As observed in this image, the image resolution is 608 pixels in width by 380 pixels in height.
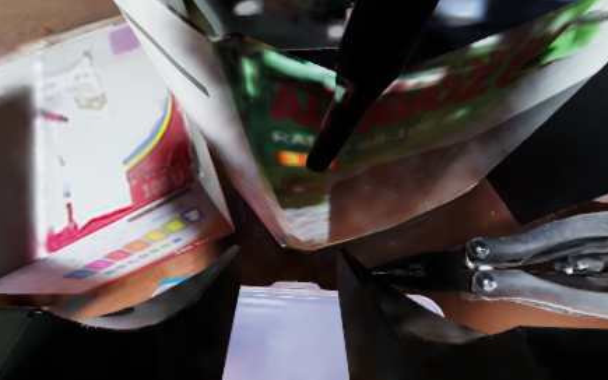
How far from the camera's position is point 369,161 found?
0.283ft

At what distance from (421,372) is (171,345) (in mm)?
52

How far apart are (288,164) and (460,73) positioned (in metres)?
0.043

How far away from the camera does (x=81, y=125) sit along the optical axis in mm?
127

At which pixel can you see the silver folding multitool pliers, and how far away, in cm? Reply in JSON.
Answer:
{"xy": [598, 234], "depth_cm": 17.9}

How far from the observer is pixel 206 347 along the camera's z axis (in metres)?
0.097

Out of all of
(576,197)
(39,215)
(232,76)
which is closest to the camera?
(232,76)

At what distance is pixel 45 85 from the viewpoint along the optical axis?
131mm

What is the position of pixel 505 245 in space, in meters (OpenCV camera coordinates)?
(0.104, 0.029, 0.177)

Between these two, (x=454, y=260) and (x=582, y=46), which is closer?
(x=582, y=46)

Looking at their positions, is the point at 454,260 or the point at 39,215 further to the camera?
the point at 454,260

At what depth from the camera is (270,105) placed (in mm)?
69

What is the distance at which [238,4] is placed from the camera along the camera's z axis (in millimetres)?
77

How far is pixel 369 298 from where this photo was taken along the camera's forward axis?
9.1cm

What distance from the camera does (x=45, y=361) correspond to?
1.41 inches

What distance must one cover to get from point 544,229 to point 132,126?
0.205 metres

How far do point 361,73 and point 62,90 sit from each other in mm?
136

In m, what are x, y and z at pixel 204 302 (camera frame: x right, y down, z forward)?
(-0.029, 0.033, 0.093)
